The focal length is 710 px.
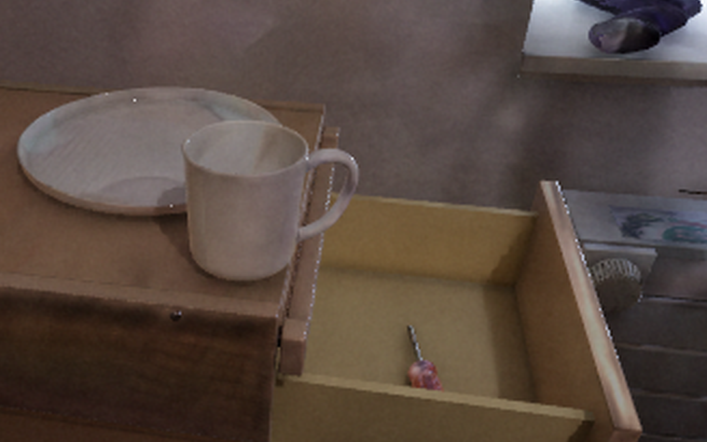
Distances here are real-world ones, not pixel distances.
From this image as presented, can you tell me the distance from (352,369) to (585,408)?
0.232 metres

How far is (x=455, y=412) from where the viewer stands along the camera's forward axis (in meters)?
0.586

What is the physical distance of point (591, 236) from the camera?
90.0cm

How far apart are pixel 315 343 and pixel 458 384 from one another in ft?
0.505

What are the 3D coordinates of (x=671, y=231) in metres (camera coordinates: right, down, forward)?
(0.361, 0.023, 0.921)

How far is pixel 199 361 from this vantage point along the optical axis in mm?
529

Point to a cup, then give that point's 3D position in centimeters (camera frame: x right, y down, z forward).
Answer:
(231, 169), at (-10.0, -3.8, 57.0)

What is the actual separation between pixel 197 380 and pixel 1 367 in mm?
171

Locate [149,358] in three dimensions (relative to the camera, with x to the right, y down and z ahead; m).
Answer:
(-0.161, 0.109, 0.531)

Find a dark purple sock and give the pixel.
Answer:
[639, 14]

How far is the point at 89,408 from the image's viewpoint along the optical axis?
1.848ft

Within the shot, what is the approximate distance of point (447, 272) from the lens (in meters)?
0.898

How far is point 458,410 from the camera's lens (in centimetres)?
58.5

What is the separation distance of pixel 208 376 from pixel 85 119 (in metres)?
0.367

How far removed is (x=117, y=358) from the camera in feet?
1.747

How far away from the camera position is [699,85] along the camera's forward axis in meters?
0.927
